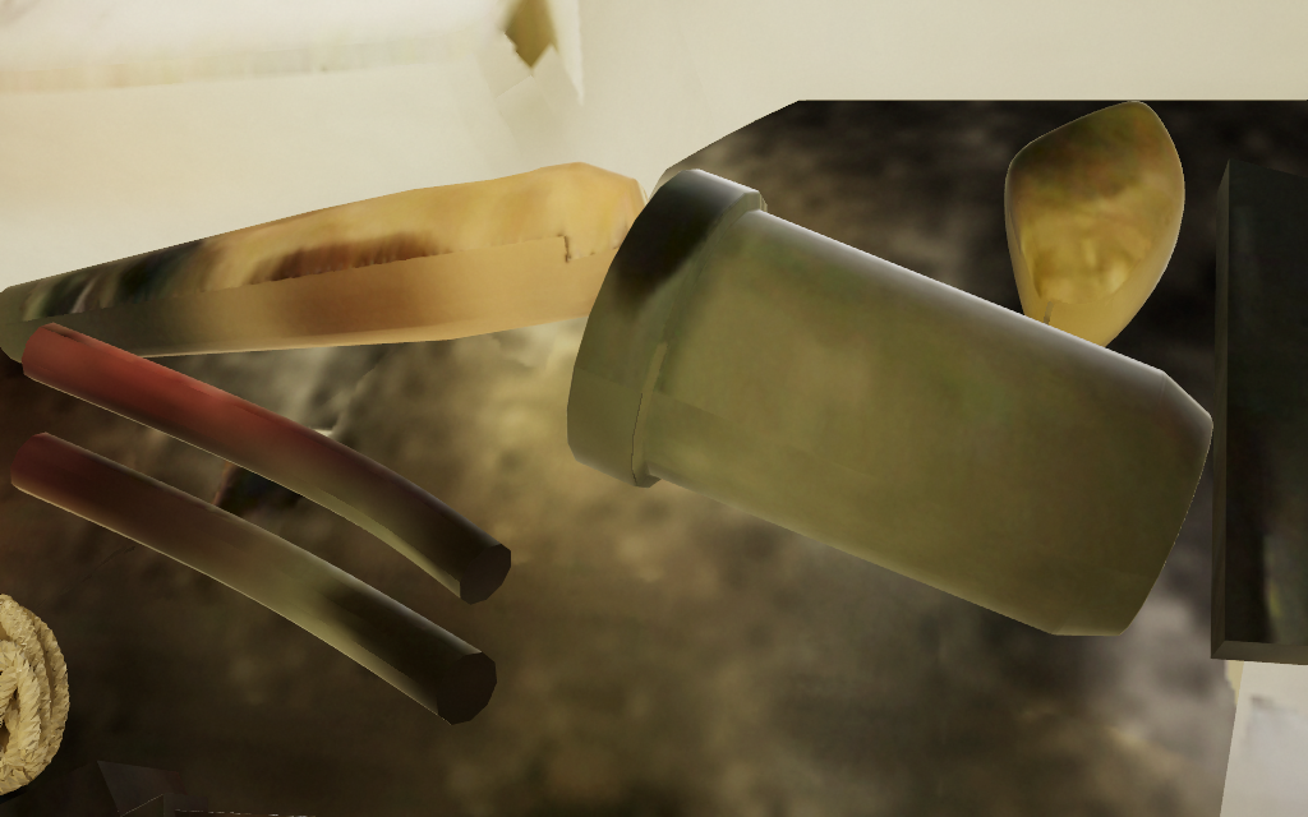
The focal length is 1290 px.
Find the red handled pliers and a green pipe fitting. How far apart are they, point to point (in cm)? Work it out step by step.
Red handled pliers: at (323, 596), depth: about 23.3 cm
Green pipe fitting: at (957, 487), depth: about 19.3 cm
Offset in the image plane: about 10.7 cm
Depth offset = 23.3 - 19.3 = 4.0 cm
Straight-line distance = sqrt(offset in the image plane^2 + depth offset^2) = sqrt(10.7^2 + 4.0^2) = 11.4 cm
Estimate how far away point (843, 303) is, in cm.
20.1
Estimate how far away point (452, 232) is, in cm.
24.4
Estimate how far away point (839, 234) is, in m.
0.265
